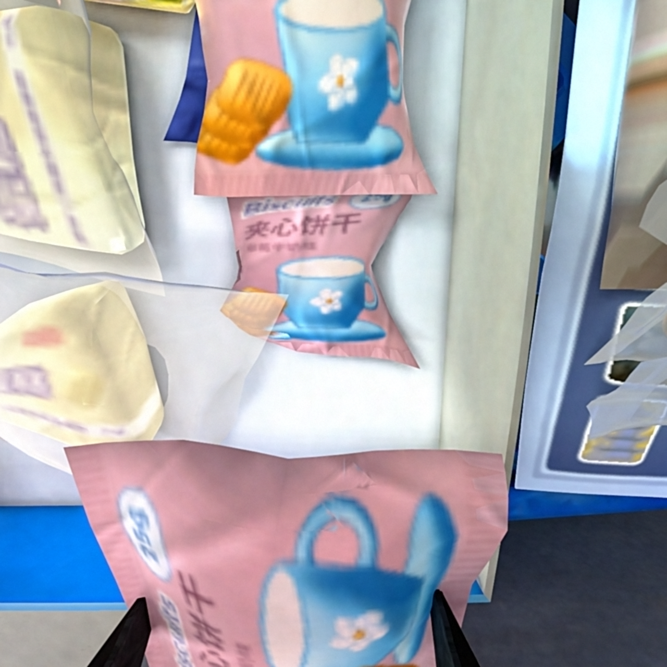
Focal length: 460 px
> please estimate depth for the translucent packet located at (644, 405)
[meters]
0.166 meters
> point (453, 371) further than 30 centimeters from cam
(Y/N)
N
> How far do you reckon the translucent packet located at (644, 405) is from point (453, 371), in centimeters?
7.0 centimeters
